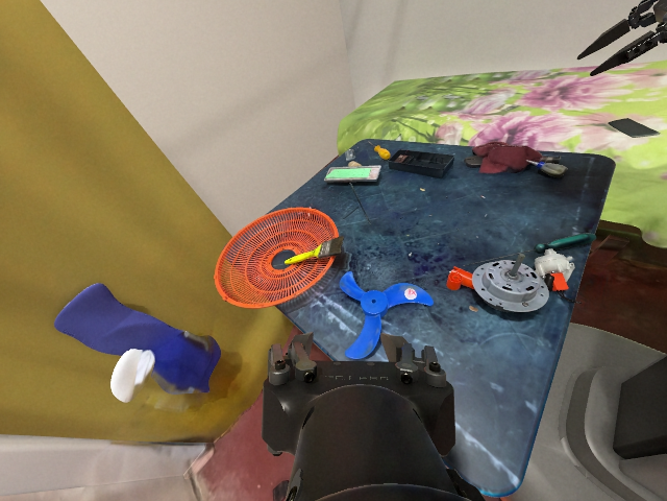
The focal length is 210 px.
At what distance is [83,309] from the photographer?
45.0 cm

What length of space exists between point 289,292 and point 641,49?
2.265ft

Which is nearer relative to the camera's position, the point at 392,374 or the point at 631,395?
the point at 392,374

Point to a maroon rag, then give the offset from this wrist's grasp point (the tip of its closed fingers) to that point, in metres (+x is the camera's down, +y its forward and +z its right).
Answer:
[501,153], offset (-0.341, 0.342, 0.431)

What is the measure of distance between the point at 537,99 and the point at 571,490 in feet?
4.923

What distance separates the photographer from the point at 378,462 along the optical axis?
48 millimetres

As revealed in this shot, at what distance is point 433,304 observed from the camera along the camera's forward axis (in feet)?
1.279

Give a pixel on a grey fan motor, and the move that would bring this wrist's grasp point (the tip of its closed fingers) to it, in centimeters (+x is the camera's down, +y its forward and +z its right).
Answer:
(516, 287), offset (-3.2, 9.6, 25.7)

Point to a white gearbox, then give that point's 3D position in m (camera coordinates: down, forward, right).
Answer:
(554, 279), at (0.046, 0.343, 0.357)

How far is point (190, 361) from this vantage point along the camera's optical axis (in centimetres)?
65.5

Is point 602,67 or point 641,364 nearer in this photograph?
point 602,67

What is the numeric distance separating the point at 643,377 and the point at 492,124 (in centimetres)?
104.0

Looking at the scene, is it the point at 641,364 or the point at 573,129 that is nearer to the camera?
the point at 641,364

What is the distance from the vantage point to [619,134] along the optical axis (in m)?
0.779

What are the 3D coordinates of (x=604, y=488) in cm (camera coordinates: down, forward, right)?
(48.1, 42.9, 54.8)

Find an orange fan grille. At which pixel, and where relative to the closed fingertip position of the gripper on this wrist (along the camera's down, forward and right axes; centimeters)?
[218,284], offset (-0.7, 27.8, -28.3)

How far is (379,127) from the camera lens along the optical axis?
135.9 cm

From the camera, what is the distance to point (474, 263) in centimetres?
42.4

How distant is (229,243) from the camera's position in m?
0.591

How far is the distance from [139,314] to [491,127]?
149.8 cm

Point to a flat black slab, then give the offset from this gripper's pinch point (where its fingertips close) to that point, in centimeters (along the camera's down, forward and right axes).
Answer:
(628, 123), offset (-56.3, 58.2, 109.9)

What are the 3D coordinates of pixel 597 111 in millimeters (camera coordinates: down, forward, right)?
(-582, 891, 1105)
